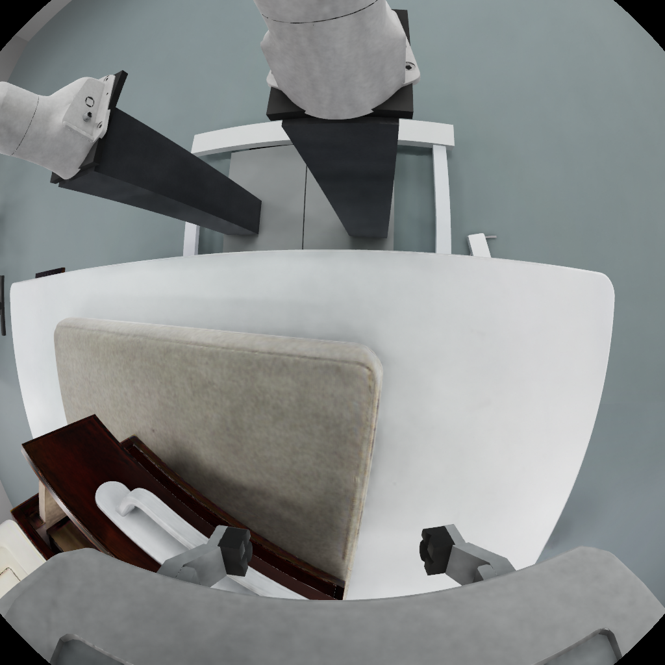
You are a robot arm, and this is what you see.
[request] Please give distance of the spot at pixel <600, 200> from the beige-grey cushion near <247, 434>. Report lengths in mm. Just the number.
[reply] 1632
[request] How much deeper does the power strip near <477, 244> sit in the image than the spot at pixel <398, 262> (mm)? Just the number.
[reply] 720
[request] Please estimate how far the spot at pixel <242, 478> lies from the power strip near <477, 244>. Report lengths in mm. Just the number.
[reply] 1094
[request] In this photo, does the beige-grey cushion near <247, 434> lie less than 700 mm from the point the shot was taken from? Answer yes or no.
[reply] Yes
